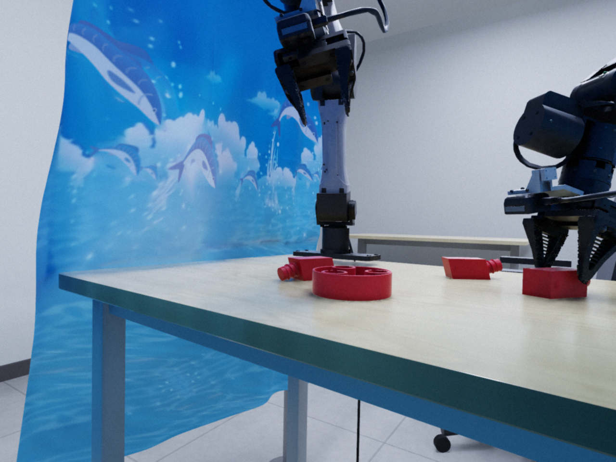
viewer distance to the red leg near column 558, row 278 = 0.48m
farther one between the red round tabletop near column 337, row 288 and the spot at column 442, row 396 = The red round tabletop near column 337, row 288
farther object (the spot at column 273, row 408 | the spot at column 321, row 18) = The spot at column 273, row 408
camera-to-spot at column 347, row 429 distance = 1.55m
